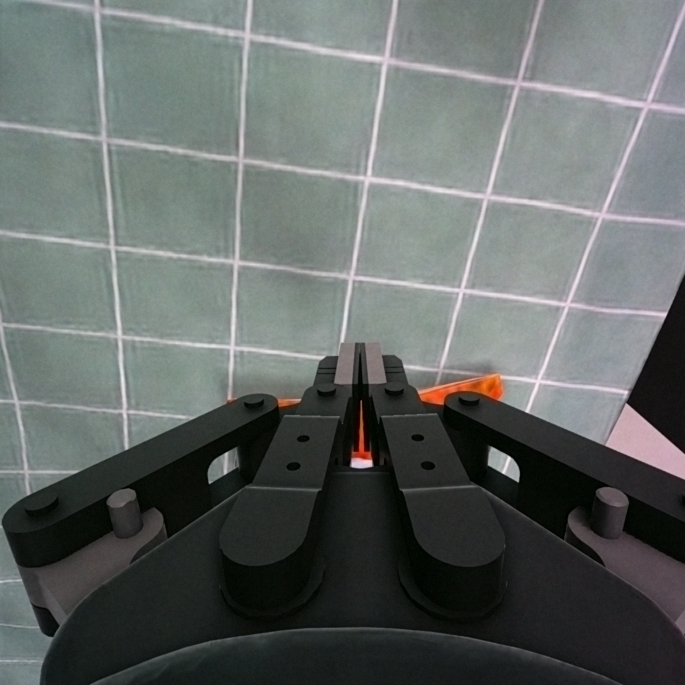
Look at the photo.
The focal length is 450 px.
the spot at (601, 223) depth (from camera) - 17.8 cm
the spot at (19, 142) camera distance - 15.8 cm
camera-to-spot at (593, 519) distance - 7.9 cm
